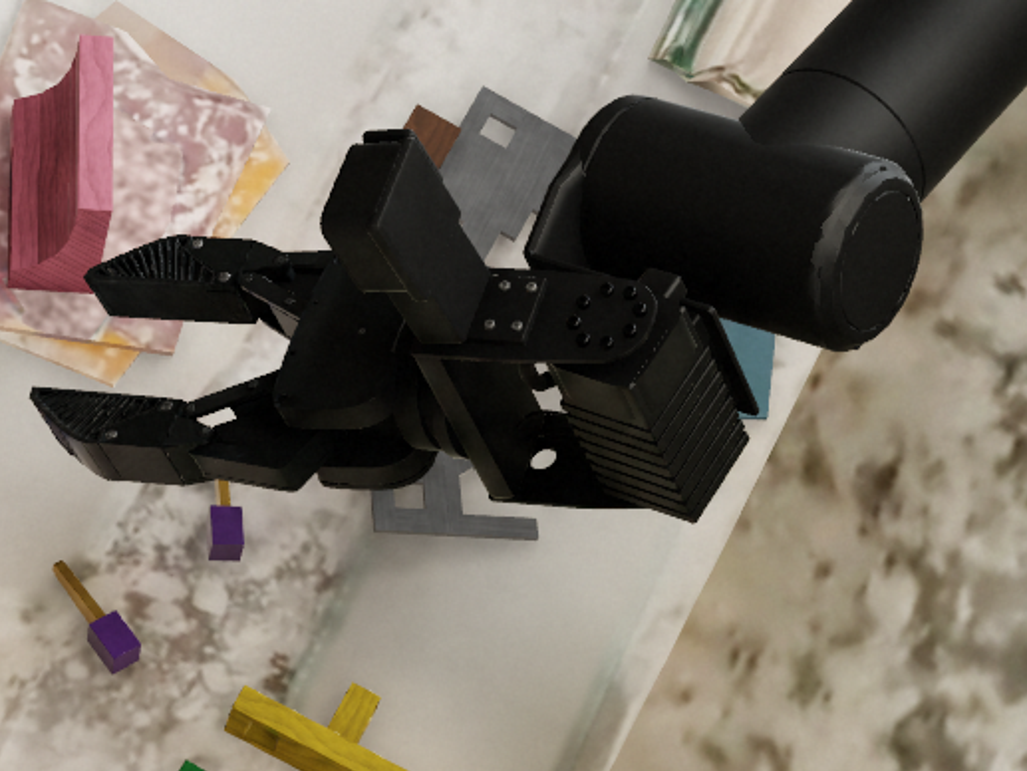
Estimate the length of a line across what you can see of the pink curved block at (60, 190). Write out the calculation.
True span ≈ 9.7 cm
Opposite edges: (60, 79), (60, 292)
Apparent span = 292 - 79 = 213 px
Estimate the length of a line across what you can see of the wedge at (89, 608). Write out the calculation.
True span ≈ 5.6 cm
Opposite edges: (57, 562), (130, 665)
Apparent span = √((130 - 57)² + (665 - 562)²) = 126 px
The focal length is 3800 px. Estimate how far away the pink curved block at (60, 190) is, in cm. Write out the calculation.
Depth = focal length × true span / apparent span = 3800 × 9.7 / 213 = 173.1 cm
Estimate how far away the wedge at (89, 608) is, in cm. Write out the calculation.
Depth = focal length × true span / apparent span = 3800 × 5.6 / 126 = 168.9 cm
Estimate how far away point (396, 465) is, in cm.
144.9
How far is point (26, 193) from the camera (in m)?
1.689
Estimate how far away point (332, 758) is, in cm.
158.8
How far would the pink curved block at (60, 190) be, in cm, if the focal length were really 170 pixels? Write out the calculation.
Depth = focal length × true span / apparent span = 170 × 9.7 / 213 = 7.7 cm
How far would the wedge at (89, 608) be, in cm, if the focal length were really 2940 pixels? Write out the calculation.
Depth = focal length × true span / apparent span = 2940 × 5.6 / 126 = 130.7 cm
